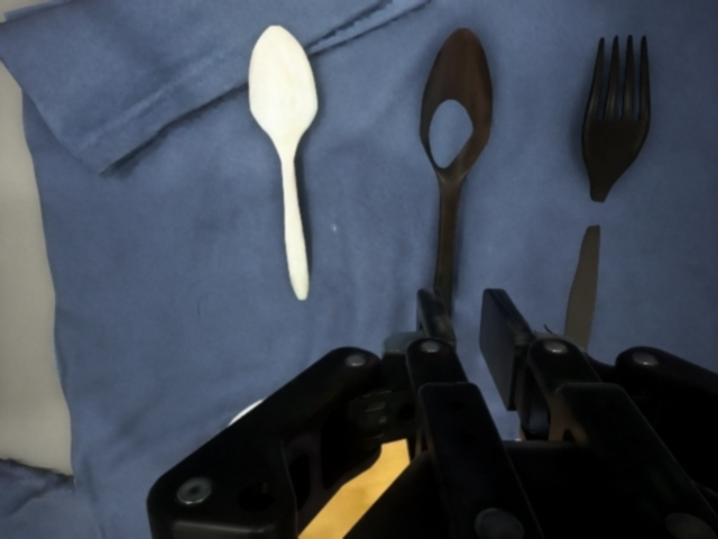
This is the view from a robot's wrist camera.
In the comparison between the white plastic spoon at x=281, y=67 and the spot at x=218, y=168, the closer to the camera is the white plastic spoon at x=281, y=67.
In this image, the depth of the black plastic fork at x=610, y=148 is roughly 236mm.
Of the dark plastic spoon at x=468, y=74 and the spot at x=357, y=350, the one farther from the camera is the dark plastic spoon at x=468, y=74.
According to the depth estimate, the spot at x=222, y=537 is 77mm from the camera.
